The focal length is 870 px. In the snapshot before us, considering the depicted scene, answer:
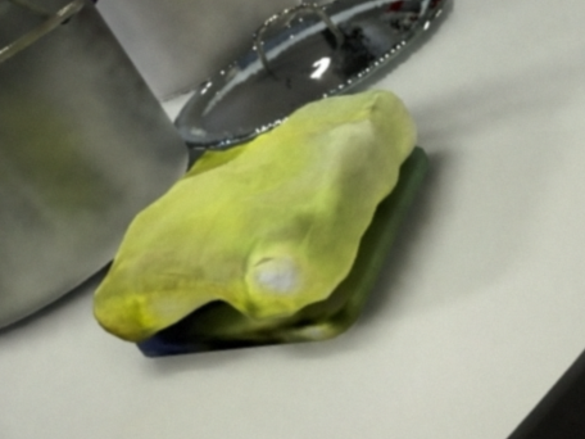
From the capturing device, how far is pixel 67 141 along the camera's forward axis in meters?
0.212

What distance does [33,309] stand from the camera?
0.723ft

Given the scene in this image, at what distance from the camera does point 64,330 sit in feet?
0.674

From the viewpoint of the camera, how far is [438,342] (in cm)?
13.0

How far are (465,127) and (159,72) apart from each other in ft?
0.569

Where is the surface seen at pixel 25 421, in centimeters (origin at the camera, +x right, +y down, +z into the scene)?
(-5.4, 4.1, 17.8)

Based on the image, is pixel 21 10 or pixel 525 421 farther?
pixel 21 10

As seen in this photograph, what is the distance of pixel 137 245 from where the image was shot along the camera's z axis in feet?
0.540

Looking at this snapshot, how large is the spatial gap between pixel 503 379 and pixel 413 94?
11.1cm

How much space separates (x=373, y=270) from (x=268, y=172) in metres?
0.028

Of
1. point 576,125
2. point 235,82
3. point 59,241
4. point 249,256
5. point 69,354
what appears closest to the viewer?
point 249,256

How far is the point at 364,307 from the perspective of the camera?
0.148 m

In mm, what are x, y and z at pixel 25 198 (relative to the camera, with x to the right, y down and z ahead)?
(-64, -5, 209)

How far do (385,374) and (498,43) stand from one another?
0.113m

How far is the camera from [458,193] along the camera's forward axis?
0.534ft

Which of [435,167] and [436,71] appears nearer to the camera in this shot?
[435,167]

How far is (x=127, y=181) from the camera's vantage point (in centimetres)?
22.3
